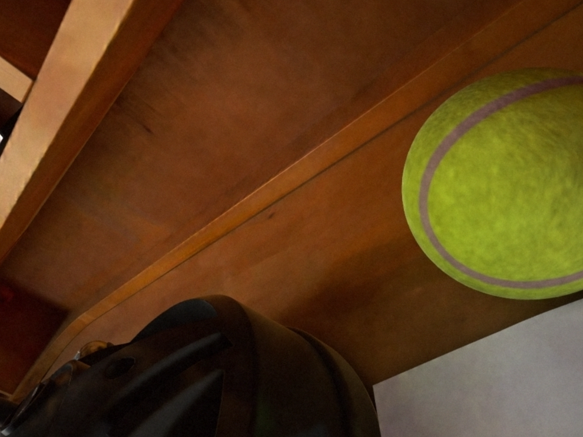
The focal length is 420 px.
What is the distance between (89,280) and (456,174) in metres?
0.609

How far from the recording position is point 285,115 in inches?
12.90

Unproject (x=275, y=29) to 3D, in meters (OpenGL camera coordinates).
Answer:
(-0.010, 0.125, -0.280)

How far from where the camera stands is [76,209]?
0.482m

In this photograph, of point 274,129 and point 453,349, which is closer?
point 453,349

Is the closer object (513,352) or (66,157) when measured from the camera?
(513,352)

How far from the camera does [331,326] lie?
19.5 cm

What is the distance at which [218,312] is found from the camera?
0.498 ft

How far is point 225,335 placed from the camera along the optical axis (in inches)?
5.39

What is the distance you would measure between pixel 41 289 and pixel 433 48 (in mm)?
663

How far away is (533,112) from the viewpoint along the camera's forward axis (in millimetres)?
93

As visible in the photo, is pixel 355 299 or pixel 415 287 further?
pixel 355 299

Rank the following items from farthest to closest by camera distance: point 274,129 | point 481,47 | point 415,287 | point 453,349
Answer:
point 274,129
point 481,47
point 415,287
point 453,349

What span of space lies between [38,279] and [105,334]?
0.213 metres

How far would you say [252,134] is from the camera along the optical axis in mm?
349

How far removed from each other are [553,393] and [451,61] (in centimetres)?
18.6

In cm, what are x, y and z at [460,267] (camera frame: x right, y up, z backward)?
(4.4, -1.3, -10.9)

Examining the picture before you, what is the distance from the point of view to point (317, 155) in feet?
0.981

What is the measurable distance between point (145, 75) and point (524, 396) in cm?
32.3

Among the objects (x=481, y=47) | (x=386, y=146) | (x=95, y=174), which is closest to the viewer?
(x=481, y=47)

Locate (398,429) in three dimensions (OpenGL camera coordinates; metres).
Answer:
(0.031, -0.061, -0.121)

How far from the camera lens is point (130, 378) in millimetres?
124

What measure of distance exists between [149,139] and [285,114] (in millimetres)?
133
